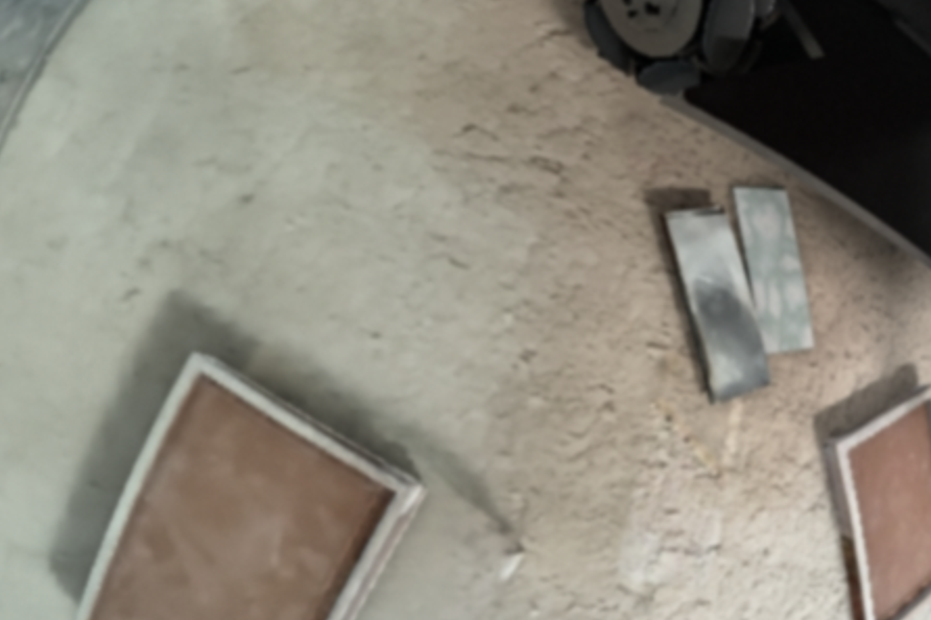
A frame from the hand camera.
### Figure out whether the framed tile located at (178,587) or the reddish-brown framed tile located at (881,550) is nearer the camera.
(1) the reddish-brown framed tile
(2) the framed tile
2

### What is the distance between the camera and the cloudy grey rectangular slab located at (706,297)?
(1) 0.07 m
(2) 0.34 m
(3) 0.73 m
(4) 0.16 m
2

### Tell me the distance from the viewpoint to the pale grey-green rectangular slab located at (769,239).
(1) 0.36 m
(2) 0.52 m
1

### distance the pale grey-green rectangular slab located at (769,239) and the cloudy grey rectangular slab located at (706,297)
(1) 0.05 m
(2) 0.08 m
(3) 0.11 m
2

